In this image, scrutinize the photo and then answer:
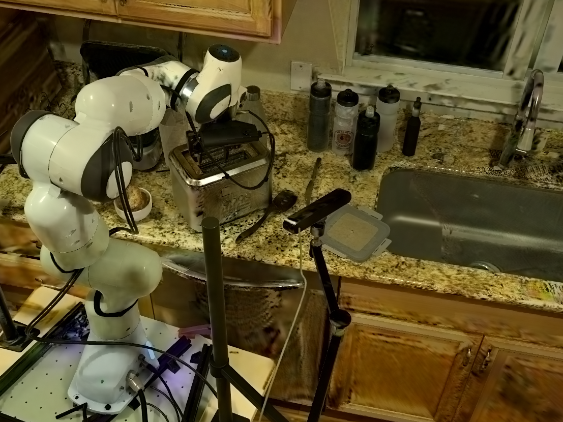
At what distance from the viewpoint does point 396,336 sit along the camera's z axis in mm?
2096

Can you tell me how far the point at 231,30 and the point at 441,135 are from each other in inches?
32.92

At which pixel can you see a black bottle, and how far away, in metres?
[367,143], 2.094 metres

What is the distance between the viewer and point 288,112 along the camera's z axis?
234.1cm

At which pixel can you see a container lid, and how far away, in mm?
[368,236], 1970 mm

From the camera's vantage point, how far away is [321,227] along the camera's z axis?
1494 mm

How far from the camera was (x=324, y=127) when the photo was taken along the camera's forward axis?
2.172 m

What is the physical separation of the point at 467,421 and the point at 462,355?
382 mm

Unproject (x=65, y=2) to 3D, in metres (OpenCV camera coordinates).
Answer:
(-0.585, -0.565, 1.864)

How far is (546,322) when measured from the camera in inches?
74.74

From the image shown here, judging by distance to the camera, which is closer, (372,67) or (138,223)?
(138,223)

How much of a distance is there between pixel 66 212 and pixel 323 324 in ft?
3.732

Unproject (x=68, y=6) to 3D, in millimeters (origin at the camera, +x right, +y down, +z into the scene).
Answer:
(-577, -556, 1871)

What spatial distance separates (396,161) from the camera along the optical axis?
2.221m

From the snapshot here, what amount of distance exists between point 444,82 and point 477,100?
125mm

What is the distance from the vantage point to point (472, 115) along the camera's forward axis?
87.46 inches

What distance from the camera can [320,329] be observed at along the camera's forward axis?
214.5 centimetres

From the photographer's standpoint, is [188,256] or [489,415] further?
[489,415]

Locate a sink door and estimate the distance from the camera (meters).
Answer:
[383, 364], 2.213 meters

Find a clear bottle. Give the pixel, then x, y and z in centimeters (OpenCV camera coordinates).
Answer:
(344, 142), at (20.1, -21.9, 218.4)
